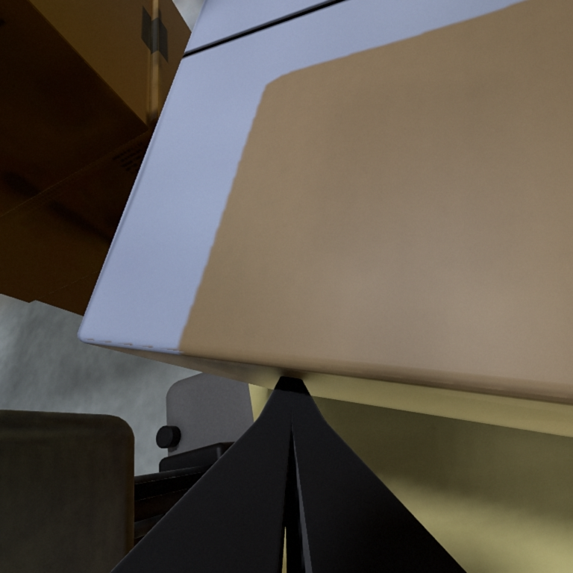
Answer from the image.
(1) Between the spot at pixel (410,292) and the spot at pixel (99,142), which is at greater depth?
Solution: The spot at pixel (99,142).
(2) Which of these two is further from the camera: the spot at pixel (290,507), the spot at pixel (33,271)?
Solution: The spot at pixel (33,271).
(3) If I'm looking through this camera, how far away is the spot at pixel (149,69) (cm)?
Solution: Approximately 60.9 cm.
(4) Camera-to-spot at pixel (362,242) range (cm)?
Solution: Approximately 7.9 cm.
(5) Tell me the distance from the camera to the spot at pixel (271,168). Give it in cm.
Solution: Approximately 10.0 cm.
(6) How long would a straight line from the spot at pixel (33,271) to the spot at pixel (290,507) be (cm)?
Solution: Approximately 96.5 cm.
